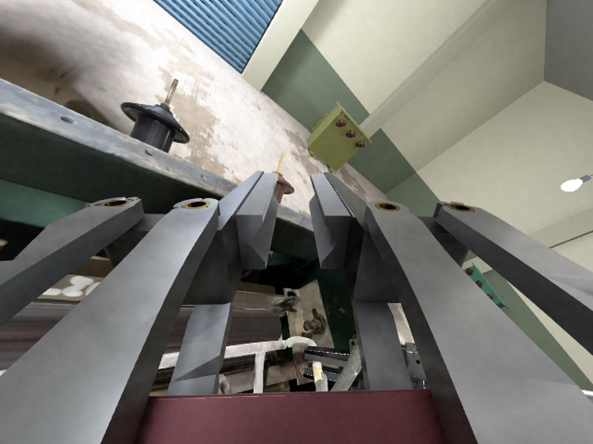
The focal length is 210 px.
From the camera's viewpoint, the closer of the surface at 158,254 and the surface at 256,356 is the surface at 158,254.
The surface at 3,361 has a depth from the camera of 7.4in.
The surface at 87,134 sits 8.8in from the camera.
When the surface at 46,159 and the surface at 66,403 are compared by distance to the camera, the closer is the surface at 66,403.
Relative to the camera, the surface at 125,181 sits at a depth of 10.2in.
The estimated distance from the surface at 87,134 to the surface at 46,159 is 2.0in.
